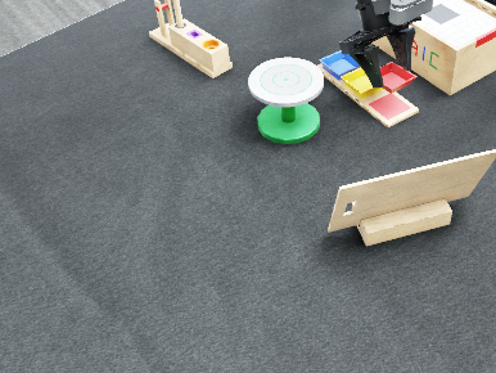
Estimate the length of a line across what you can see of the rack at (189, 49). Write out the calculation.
Real size: about 6.7 cm
Edge pixels: (177, 53), (199, 27)
Size in the image = sqrt((199 - 177)^2 + (53 - 27)^2) = 34 px
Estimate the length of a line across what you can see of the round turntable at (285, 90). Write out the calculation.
Real size: about 14.1 cm
Edge pixels: (285, 58), (285, 143)
Size in the image = 143 - 58 = 85 px
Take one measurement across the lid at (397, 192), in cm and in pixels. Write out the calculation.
Real size: about 22.1 cm
Edge pixels: (332, 209), (485, 171)
Size in the image = sqrt((485 - 332)^2 + (209 - 171)^2) = 158 px
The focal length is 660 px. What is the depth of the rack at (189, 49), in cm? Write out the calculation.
Depth = focal length * real size / size in the image = 660 * 6.7 / 34 = 130.1 cm
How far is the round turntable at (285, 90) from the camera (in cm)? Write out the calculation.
Depth = focal length * real size / size in the image = 660 * 14.1 / 85 = 109.5 cm
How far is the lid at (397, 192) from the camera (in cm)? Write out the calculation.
Depth = focal length * real size / size in the image = 660 * 22.1 / 158 = 92.3 cm
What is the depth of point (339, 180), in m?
1.027
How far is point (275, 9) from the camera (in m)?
1.369
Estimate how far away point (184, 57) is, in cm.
124.0
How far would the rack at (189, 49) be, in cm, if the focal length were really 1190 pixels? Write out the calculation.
Depth = focal length * real size / size in the image = 1190 * 6.7 / 34 = 234.5 cm
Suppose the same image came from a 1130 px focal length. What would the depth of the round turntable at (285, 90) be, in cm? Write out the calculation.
Depth = focal length * real size / size in the image = 1130 * 14.1 / 85 = 187.4 cm
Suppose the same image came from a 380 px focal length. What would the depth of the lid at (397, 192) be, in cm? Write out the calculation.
Depth = focal length * real size / size in the image = 380 * 22.1 / 158 = 53.2 cm
